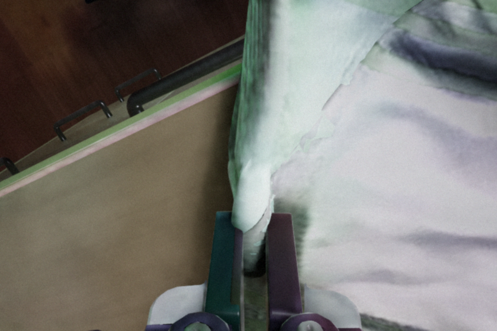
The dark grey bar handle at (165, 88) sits 15.6 cm from the gripper's fingertips.
